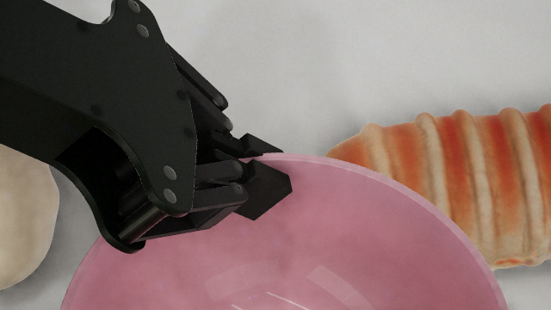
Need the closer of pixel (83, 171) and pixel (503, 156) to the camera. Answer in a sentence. Between pixel (83, 171) and pixel (503, 156), the one more in the foreground is pixel (83, 171).
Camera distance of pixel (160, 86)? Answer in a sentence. In this image, the depth of pixel (160, 86) is roughly 70.1 centimetres.
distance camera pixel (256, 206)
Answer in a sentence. The distance from the camera to pixel (256, 206) is 73.3 centimetres.
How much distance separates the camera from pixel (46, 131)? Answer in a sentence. Measured from the camera, pixel (46, 131) is 66.3 centimetres away.
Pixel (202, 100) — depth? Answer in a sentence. The z-distance from the camera to pixel (202, 100) is 72.2 centimetres.
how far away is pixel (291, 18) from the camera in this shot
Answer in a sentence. The image puts pixel (291, 18) at a depth of 89.5 centimetres.
